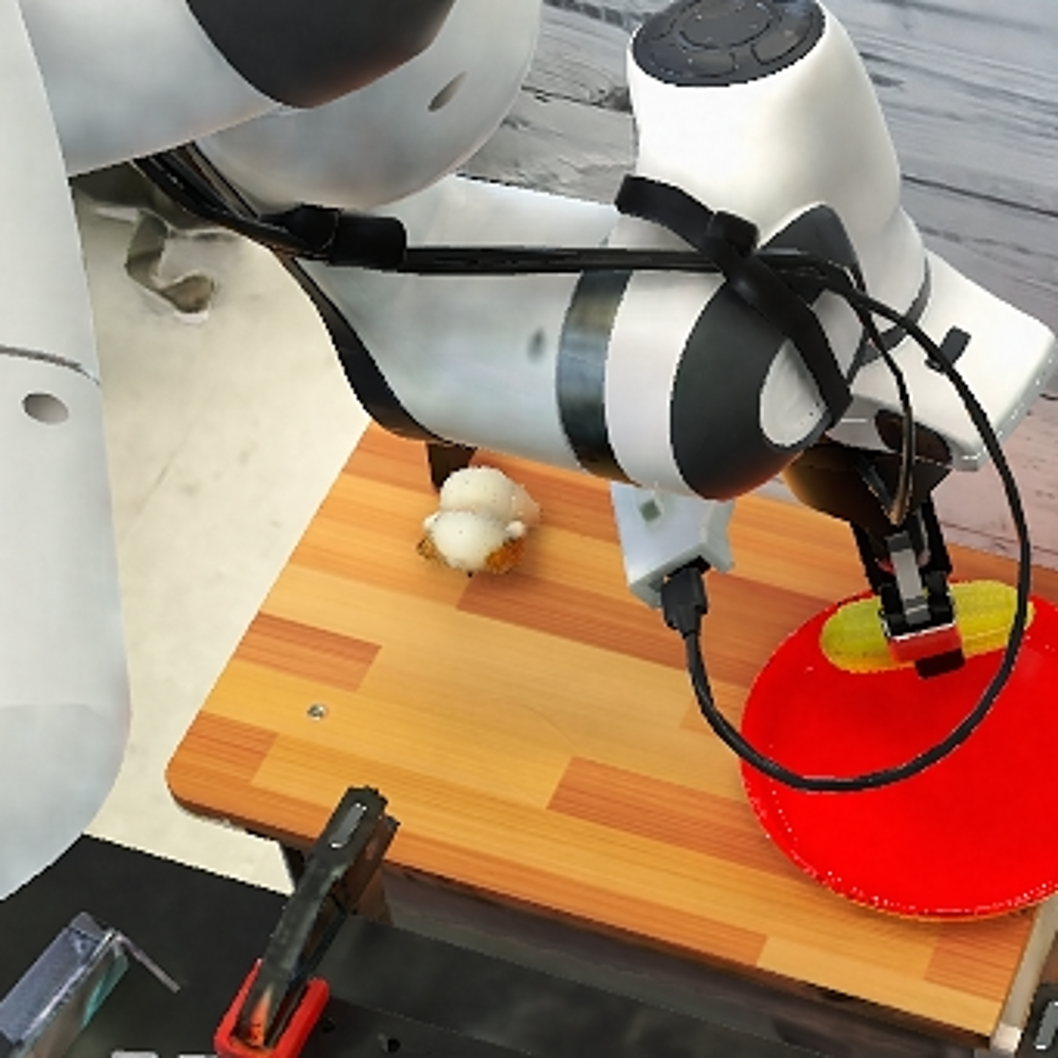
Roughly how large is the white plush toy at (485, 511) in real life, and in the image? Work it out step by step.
Actual size ≈ 5.3 cm
Edges: (457, 570), (504, 474)
Apparent size = √((504 − 457)² + (570 − 474)²) = 107 px
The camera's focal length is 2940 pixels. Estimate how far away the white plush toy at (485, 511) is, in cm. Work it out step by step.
Depth = focal length × actual size ÷ apparent size = 2940 × 5.3 ÷ 107 = 145.6 cm
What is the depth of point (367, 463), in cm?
144.6
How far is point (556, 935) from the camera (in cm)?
132.5
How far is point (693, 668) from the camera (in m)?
1.090
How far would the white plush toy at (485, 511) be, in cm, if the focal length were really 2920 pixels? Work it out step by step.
Depth = focal length × actual size ÷ apparent size = 2920 × 5.3 ÷ 107 = 144.6 cm
